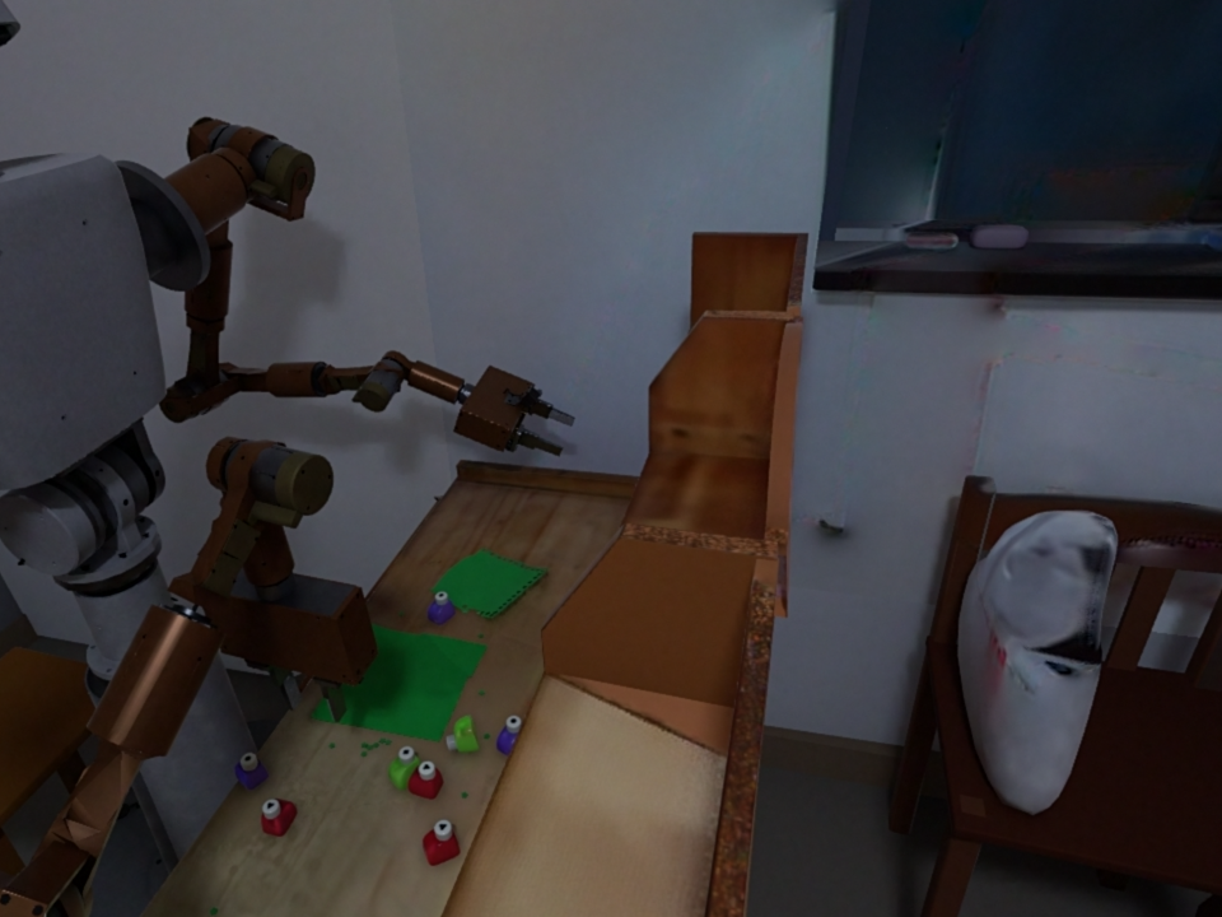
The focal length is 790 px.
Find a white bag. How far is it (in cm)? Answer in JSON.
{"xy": [1026, 614], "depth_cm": 98.5}
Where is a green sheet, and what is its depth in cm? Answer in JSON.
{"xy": [488, 589], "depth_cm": 105.3}
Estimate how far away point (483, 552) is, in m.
1.127
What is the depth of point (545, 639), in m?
0.504
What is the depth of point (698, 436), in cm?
79.4
